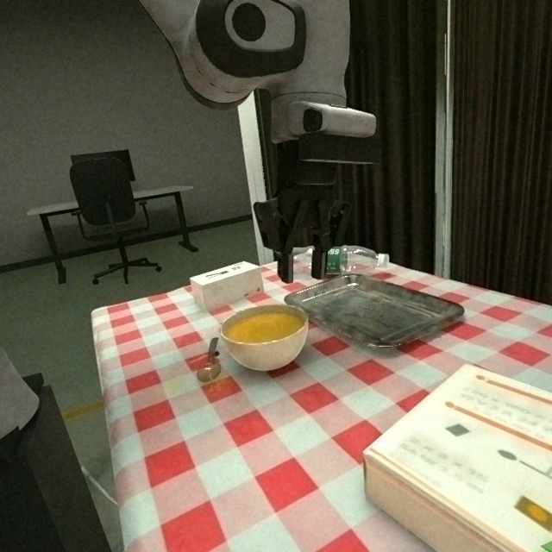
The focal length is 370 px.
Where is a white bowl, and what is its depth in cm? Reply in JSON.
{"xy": [273, 357], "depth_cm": 44.0}
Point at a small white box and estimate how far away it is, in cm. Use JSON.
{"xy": [222, 293], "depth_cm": 68.8}
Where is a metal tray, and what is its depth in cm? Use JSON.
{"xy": [414, 316], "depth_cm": 55.6}
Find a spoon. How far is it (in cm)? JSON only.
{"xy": [214, 366], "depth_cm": 48.9}
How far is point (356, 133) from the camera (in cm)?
38.6
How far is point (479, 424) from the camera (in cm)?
29.2
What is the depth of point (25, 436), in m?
0.410
